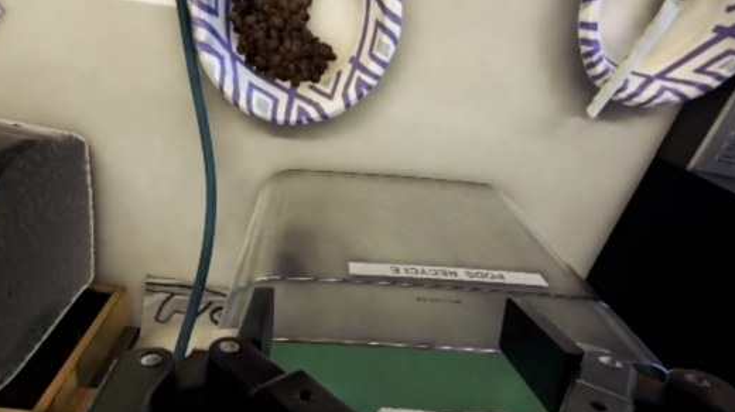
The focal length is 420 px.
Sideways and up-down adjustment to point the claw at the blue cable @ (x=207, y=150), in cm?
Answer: It needs 10.9 centimetres left and 4.7 centimetres up.
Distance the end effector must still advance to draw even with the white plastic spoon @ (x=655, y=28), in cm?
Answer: Close to 16.2 centimetres.
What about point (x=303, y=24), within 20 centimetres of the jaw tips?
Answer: No.
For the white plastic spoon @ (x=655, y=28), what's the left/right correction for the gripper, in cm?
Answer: From here, 22.1 centimetres right.
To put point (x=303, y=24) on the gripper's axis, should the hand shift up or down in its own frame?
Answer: It's up.
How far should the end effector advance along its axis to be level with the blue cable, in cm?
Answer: 17.1 centimetres more.
